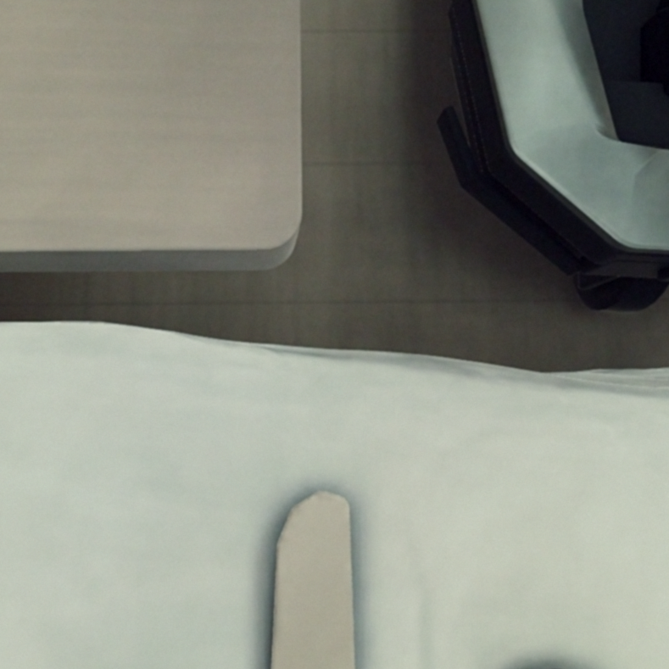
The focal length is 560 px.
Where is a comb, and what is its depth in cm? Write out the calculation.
Pixel: (323, 555)
Edge pixels: (272, 654), (354, 651)
Size in pixels = √((354 − 272)² + (654 − 651)²) = 82 px
Physical size ≈ 2.6 cm
Distance = focal length × physical size / size in pixels = 560 × 2.6 / 82 = 17.8 cm
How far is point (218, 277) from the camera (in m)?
0.75
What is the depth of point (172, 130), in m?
0.26
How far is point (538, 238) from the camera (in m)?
0.57
